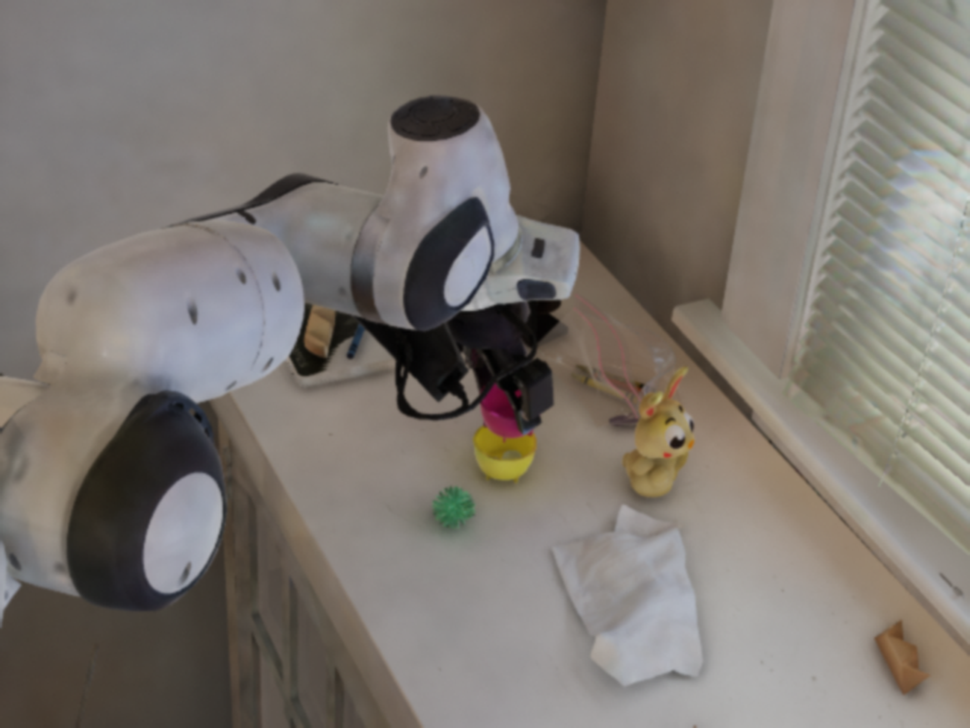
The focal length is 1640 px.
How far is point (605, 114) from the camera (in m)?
1.772
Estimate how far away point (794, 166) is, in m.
1.454
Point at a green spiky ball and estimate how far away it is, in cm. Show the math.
Pixel: (453, 502)
Endpoints: (440, 519), (467, 493)
Size in the image = √((467 − 440)² + (519 − 493)²) = 37 px
Real size ≈ 3.4 cm
Depth = focal length × real size ÷ size in the image = 1640 × 3.4 ÷ 37 = 150.7 cm
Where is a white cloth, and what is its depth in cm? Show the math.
Pixel: (640, 587)
Endpoints: (573, 603), (690, 586)
Size in the image = √((690 − 573)² + (603 − 586)²) = 118 px
Real size ≈ 10.1 cm
Depth = focal length × real size ÷ size in the image = 1640 × 10.1 ÷ 118 = 140.4 cm
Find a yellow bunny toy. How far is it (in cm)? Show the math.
Pixel: (658, 420)
Endpoints: (638, 422), (693, 440)
Size in the image = √((693 − 638)² + (440 − 422)²) = 58 px
Real size ≈ 5.4 cm
Depth = focal length × real size ÷ size in the image = 1640 × 5.4 ÷ 58 = 152.7 cm
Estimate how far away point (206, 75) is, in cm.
155.6
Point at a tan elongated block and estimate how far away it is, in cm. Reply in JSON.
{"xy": [326, 319], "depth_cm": 166.9}
